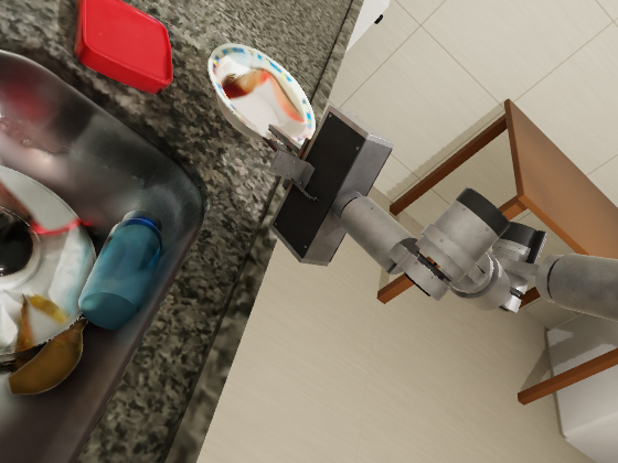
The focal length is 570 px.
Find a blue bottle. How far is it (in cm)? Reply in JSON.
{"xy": [132, 281], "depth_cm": 61.5}
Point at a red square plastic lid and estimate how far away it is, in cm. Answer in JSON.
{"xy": [141, 44], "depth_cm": 72.6}
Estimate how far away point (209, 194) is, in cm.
70.0
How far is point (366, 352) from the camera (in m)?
2.121
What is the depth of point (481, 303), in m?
0.642
